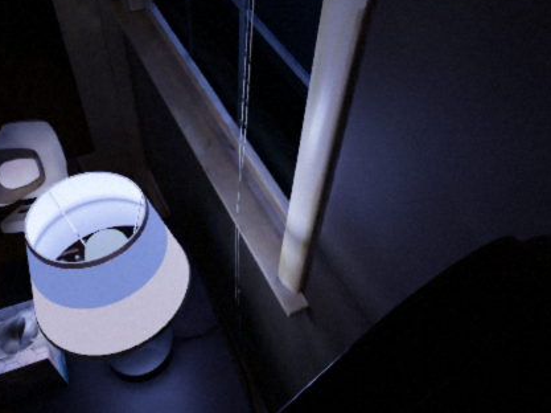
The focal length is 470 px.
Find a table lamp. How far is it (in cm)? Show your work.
Location: (85, 311)
Opposite edges: (31, 288), (190, 267)
Size in the image = sqrt((190 - 31)^2 + (288 - 267)^2) = 160 px
Actual size: about 20.9 cm
Distance from the camera = focal length * actual size / size in the image = 470 * 20.9 / 160 = 61.4 cm
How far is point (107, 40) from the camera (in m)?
1.454
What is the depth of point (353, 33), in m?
0.436
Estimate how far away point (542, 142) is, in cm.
31.2
